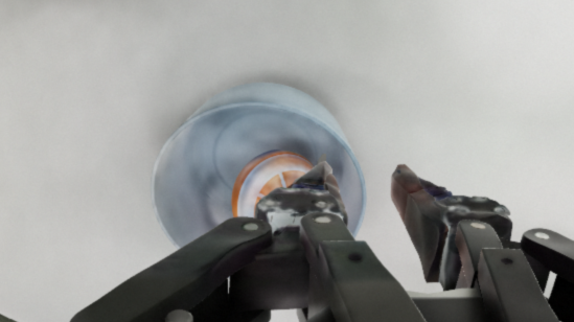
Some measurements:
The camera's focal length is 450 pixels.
[INFO] tool tip to the spot at pixel (17,289) along axis: 11 cm
[INFO] fingertips to the spot at pixel (170,111) along approach axis: 8 cm
[INFO] the spot at pixel (17,289) left/right from fingers: 27 cm left
[INFO] the spot at pixel (170,111) alignment move from the gripper axis: 11 cm left, 2 cm up
[INFO] tool-frame up/down offset to the spot at pixel (17,289): 14 cm down
